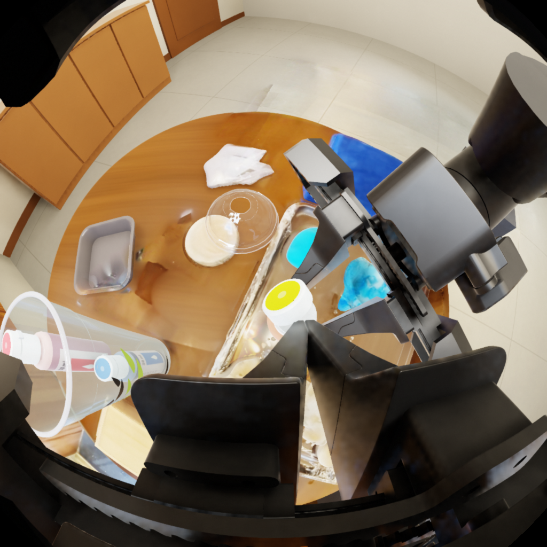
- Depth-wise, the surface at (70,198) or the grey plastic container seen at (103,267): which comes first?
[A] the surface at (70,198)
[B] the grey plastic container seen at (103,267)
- B
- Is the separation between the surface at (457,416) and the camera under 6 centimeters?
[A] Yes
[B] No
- A
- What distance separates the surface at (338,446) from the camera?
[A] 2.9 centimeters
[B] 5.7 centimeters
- B
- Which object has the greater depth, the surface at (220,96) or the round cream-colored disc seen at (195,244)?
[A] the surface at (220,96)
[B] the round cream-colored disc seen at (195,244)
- A
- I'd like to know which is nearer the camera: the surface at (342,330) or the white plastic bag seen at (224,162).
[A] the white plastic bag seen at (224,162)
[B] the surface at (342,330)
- B
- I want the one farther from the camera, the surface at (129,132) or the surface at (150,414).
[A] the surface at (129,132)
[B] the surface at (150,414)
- A
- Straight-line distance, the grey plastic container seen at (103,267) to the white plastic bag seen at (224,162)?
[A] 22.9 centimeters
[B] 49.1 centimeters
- A
